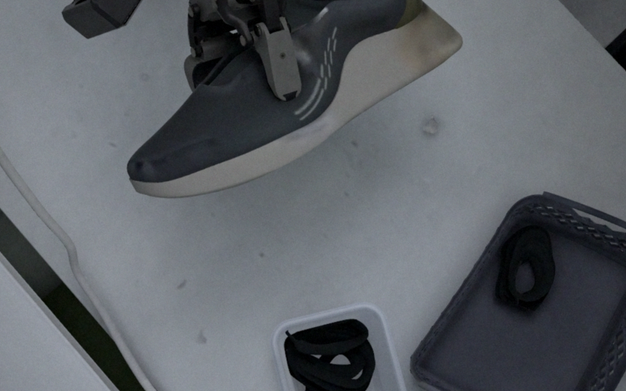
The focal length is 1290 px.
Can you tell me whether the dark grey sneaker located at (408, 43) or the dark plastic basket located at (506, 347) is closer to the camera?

The dark grey sneaker is closest.

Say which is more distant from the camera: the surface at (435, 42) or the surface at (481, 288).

The surface at (481, 288), I'd say.

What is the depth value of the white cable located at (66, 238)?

It's roughly 1039 mm from the lens.

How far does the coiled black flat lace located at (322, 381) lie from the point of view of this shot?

Maybe 1092 mm.

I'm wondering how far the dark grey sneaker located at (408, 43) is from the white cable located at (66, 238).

Best guess: 319 mm.

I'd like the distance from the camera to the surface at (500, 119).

1156 mm or so.

